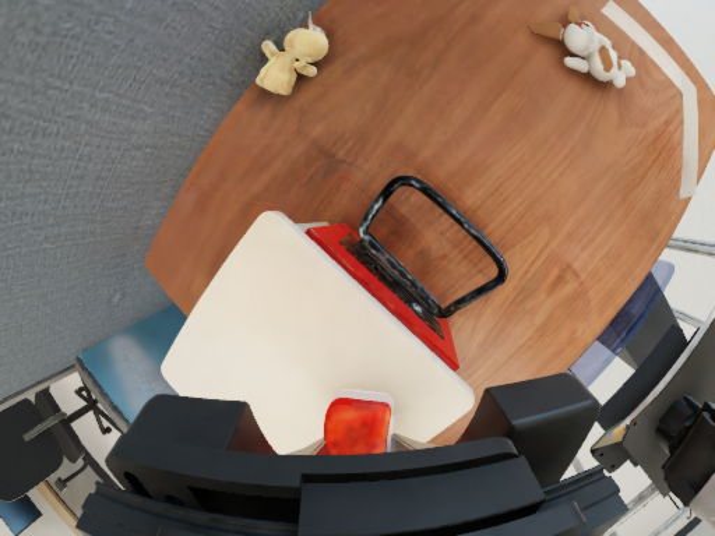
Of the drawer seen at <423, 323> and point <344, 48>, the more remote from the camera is point <344, 48>.
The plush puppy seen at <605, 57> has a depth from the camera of 6.3 inches.
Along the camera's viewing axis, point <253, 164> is 10.1 inches out.
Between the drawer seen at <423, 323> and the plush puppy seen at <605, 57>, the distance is 10.4 inches.
